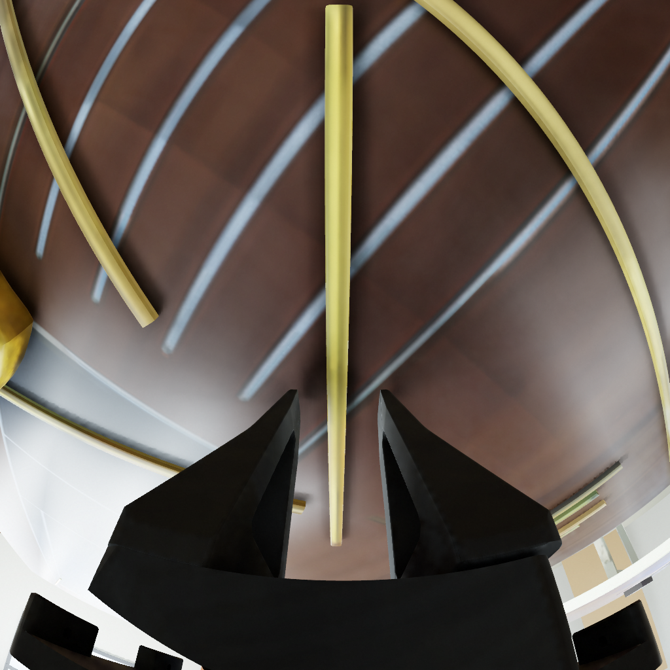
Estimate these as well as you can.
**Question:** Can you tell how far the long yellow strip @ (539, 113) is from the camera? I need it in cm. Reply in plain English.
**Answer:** It's roughly 6.4 centimeters from the lens.

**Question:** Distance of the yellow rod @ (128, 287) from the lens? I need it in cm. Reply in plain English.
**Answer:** Approximately 9.3 centimeters.

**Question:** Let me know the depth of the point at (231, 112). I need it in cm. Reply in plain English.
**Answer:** Close to 7.2 centimeters.

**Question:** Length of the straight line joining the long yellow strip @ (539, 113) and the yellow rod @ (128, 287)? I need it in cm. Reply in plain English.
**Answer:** Around 13.5 centimeters, point to point.

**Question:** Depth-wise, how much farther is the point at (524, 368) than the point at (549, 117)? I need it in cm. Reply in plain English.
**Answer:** 4.8 centimeters farther.

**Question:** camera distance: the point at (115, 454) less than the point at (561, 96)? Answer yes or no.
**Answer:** No

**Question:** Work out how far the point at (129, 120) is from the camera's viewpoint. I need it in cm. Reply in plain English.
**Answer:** About 7.0 centimeters.

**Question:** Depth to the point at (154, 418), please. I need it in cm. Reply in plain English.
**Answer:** Depth: 12.9 centimeters.

